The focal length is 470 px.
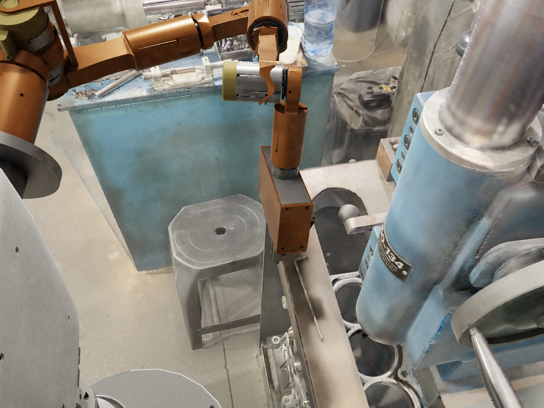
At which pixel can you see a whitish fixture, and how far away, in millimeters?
(186, 80), 1264 millimeters

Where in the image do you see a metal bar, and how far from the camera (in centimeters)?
(128,76), 127.3 centimeters

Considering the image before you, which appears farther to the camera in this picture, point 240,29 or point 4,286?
point 240,29

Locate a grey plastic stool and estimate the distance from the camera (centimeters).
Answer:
(244, 242), 149.1 centimeters

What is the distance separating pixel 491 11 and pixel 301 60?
3.402 ft

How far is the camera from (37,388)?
0.47 m

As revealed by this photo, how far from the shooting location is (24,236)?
0.50 metres

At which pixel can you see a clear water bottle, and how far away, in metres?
[314, 38], 1.297 metres

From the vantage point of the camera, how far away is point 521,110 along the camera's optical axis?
0.33 metres

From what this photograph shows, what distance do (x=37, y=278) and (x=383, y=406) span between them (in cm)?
63.6

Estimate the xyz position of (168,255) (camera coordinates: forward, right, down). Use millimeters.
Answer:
(1888, -411, 205)

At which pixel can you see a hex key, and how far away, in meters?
(299, 276), 0.796 meters

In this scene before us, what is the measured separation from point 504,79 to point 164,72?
1073 mm

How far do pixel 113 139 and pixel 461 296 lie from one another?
1118 millimetres

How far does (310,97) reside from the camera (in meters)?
1.41

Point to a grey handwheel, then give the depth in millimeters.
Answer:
(525, 295), 379 millimeters

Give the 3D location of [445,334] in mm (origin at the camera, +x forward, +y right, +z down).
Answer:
(528, 193, 145)

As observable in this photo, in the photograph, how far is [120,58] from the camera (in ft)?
2.51

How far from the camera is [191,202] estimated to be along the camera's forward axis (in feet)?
5.46

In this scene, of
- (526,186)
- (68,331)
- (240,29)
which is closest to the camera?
(526,186)

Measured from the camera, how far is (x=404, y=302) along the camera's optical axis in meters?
0.54

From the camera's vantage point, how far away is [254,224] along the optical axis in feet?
5.03

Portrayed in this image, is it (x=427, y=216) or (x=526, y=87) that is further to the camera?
(x=427, y=216)
